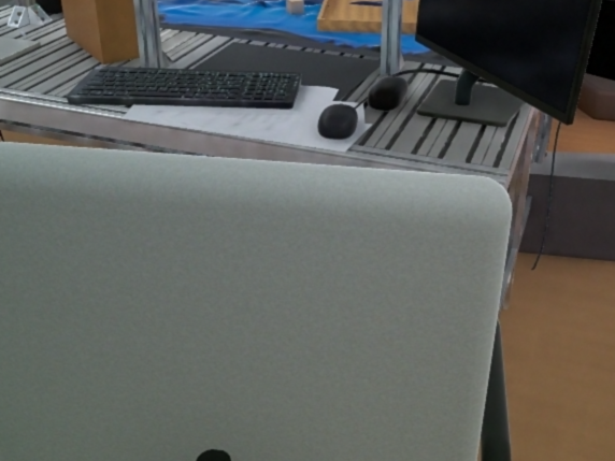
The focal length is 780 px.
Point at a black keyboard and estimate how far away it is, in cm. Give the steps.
Pixel: (262, 86)
Endpoints: (76, 85), (298, 90)
Size in the image = sqrt((298 - 76)**2 + (90 - 85)**2) = 222 px
True size ~ 37.3 cm
Distance from the camera = focal length * true size / size in the image = 780 * 37.3 / 222 = 131.1 cm
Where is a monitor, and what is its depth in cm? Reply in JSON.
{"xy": [499, 17], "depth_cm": 113.6}
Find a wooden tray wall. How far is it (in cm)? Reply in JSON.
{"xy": [322, 26], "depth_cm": 163.0}
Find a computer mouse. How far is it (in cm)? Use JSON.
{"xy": [382, 95], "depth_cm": 126.2}
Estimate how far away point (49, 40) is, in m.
1.559
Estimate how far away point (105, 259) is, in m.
0.619
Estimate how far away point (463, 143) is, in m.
1.171
